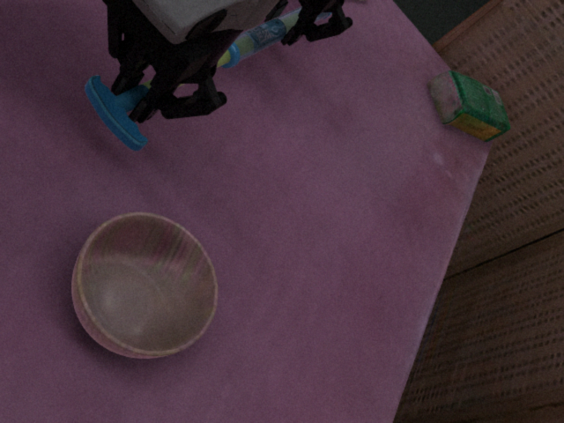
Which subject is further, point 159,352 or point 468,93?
point 468,93

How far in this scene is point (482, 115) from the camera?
0.972m

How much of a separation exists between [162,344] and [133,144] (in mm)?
178

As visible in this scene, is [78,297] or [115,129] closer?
[78,297]

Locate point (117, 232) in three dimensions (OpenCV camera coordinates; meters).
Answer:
(-0.140, 0.018, 0.473)

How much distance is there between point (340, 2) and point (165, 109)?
0.917 ft

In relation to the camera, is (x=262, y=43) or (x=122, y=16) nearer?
(x=122, y=16)

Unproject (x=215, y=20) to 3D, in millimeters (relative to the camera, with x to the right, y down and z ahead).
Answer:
(-44, -127, 370)

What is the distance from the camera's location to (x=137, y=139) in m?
0.499

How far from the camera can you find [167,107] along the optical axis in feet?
1.620

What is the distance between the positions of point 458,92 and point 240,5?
0.678 metres

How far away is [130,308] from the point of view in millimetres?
483

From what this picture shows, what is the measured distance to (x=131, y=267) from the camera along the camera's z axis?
499mm

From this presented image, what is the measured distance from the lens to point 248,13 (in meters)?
0.386

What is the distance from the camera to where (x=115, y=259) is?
1.604ft

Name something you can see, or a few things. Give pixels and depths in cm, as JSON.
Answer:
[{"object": "cream bowl", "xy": [128, 263], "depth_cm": 49.7}, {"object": "green tissue packet", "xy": [473, 116], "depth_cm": 96.8}]

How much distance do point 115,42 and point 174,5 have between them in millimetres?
163

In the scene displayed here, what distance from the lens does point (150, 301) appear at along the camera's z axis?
497 millimetres
